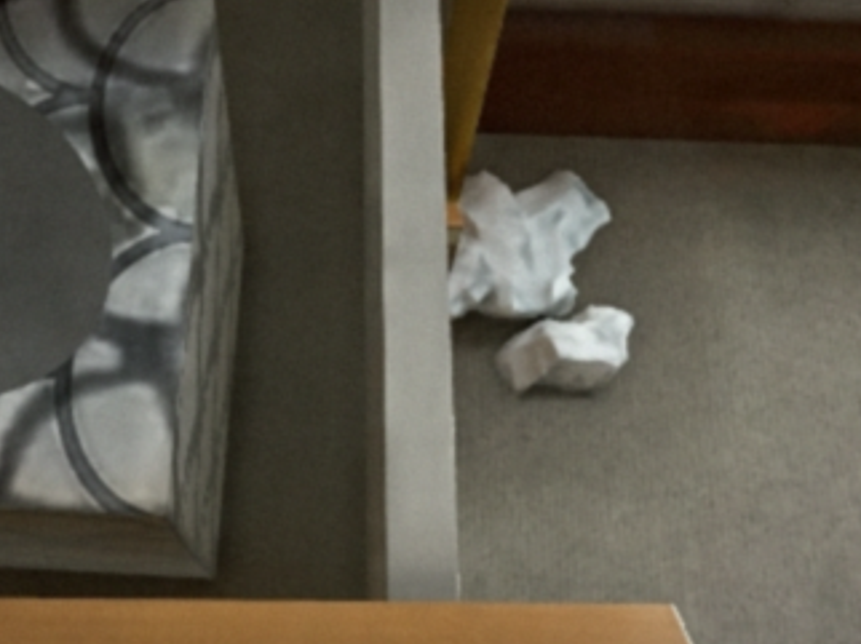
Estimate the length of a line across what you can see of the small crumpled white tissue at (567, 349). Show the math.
True size ≈ 11.1 cm
Edges: (495, 354), (625, 345)
Size in the image = √((625 - 495)² + (354 - 345)²) = 130 px
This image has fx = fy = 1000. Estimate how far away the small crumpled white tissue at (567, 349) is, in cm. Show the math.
Depth = focal length · true size / size in the image = 1000 · 11.1 / 130 = 85.4 cm
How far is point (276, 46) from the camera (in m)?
0.353
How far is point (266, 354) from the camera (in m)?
0.319
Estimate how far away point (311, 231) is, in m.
0.332
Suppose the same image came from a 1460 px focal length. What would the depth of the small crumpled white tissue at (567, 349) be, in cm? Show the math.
Depth = focal length · true size / size in the image = 1460 · 11.1 / 130 = 124.7 cm
